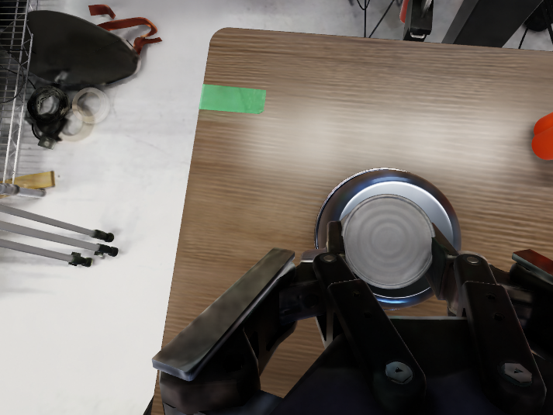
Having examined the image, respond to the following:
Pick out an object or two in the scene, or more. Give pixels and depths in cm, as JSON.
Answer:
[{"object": "black bag", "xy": [91, 53], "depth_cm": 105.5}, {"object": "black coiled cable", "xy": [52, 122], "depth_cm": 114.8}]

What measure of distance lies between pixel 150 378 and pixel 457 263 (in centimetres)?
113.7

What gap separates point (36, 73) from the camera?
1132mm

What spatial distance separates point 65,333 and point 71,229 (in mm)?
358

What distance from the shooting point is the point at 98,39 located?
102.2 centimetres

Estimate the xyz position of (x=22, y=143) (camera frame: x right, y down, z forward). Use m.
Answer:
(-0.827, -0.212, 1.184)

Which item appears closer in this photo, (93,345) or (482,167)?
(482,167)

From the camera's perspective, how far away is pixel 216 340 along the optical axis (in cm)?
8.2

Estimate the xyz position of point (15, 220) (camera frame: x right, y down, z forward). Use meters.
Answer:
(-0.832, 0.041, 1.167)

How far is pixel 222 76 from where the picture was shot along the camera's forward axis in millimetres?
304

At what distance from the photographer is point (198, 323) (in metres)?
0.09

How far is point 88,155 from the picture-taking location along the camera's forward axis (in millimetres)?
1135

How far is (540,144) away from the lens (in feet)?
0.75

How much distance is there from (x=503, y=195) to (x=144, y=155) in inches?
41.49

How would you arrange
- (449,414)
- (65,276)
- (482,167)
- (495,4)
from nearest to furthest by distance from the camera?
1. (449,414)
2. (482,167)
3. (495,4)
4. (65,276)

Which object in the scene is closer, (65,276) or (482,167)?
(482,167)

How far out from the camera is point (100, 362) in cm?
107.5

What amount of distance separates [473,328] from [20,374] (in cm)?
141.8
